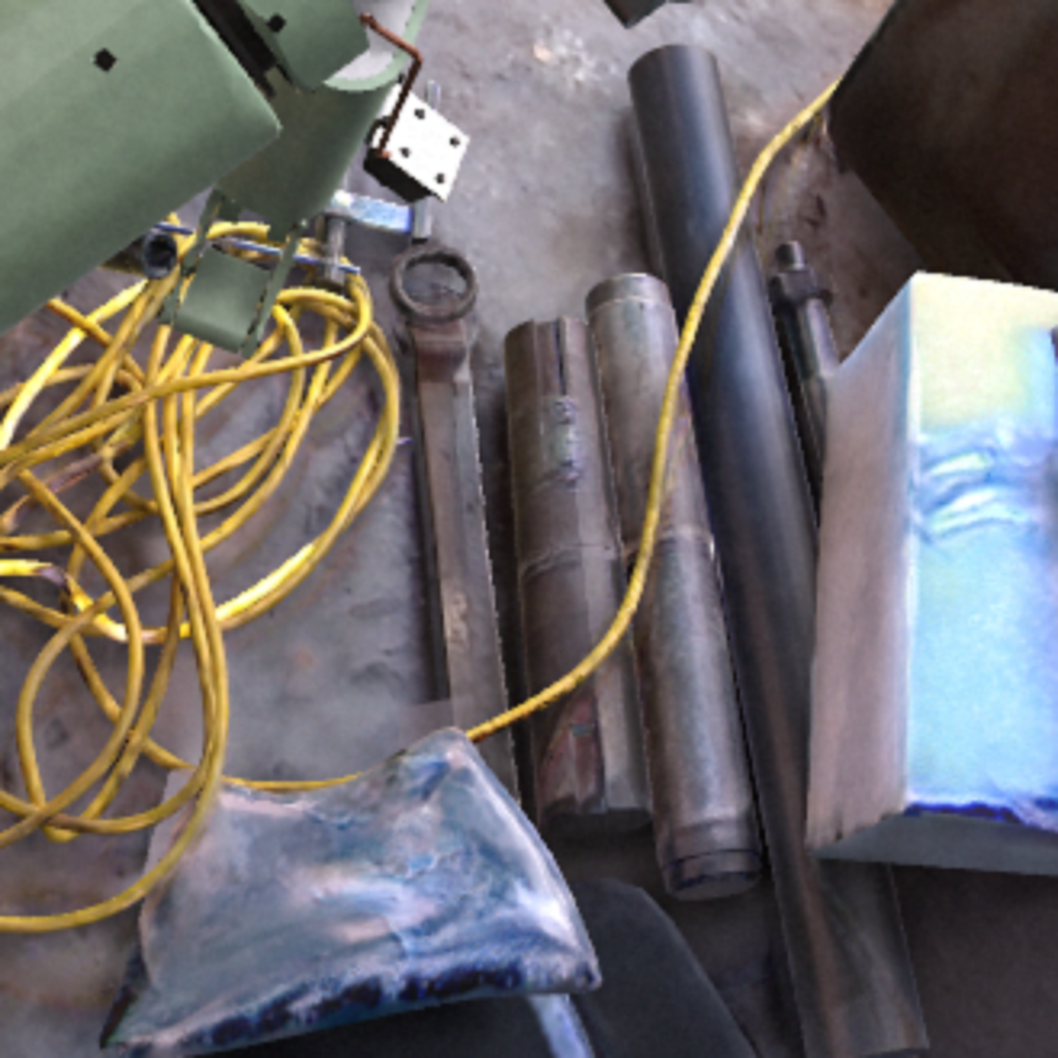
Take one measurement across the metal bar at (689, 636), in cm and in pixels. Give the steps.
Physical span: about 4.2 cm
Endpoints: (633, 646), (726, 631)
Span in pixels = sqrt((726 - 633)^2 + (646 - 631)^2) = 94 px
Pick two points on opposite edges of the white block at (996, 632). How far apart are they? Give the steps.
Physical span: about 24.2 cm
Endpoints: (978, 867), (1023, 286)
Span in pixels = sqrt((1023 - 978)^2 + (867 - 286)^2) = 583 px
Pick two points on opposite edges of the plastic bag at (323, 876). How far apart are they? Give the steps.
Physical span: about 15.9 cm
Endpoints: (141, 906), (542, 841)
Span in pixels = sqrt((542 - 141)^2 + (906 - 841)^2) = 406 px
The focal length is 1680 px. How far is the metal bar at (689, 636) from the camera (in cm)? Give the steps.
Distance from the camera = focal length * physical span / span in pixels = 1680 * 4.2 / 94 = 75.1 cm
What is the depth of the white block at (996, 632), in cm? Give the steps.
Distance from the camera = focal length * physical span / span in pixels = 1680 * 24.2 / 583 = 69.7 cm
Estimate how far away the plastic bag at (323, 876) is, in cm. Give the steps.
Distance from the camera = focal length * physical span / span in pixels = 1680 * 15.9 / 406 = 65.8 cm
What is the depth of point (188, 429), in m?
0.753
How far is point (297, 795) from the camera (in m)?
0.681
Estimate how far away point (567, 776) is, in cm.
70.3
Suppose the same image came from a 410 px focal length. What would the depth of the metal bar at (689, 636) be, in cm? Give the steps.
Distance from the camera = focal length * physical span / span in pixels = 410 * 4.2 / 94 = 18.3 cm
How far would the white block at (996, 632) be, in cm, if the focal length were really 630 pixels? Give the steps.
Distance from the camera = focal length * physical span / span in pixels = 630 * 24.2 / 583 = 26.2 cm
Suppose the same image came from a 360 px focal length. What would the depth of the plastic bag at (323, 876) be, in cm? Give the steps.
Distance from the camera = focal length * physical span / span in pixels = 360 * 15.9 / 406 = 14.1 cm
